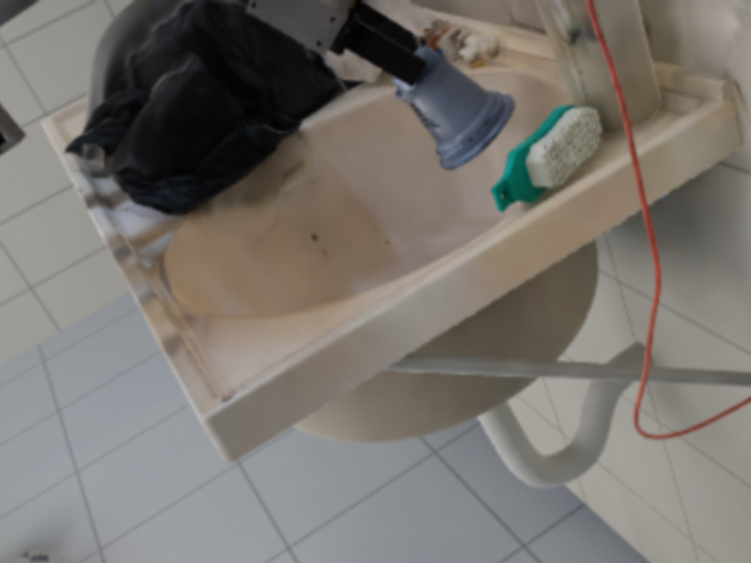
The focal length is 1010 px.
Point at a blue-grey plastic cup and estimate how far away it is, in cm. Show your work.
Location: (465, 134)
Edge pixels: (415, 81), (491, 143)
Apparent size = sqrt((491 - 415)^2 + (143 - 81)^2) = 98 px
True size ≈ 9.8 cm
Distance = focal length * true size / apparent size = 1010 * 9.8 / 98 = 101.0 cm
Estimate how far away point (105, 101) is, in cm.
125.0
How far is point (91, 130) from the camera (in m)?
1.26
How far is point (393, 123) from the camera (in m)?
1.26
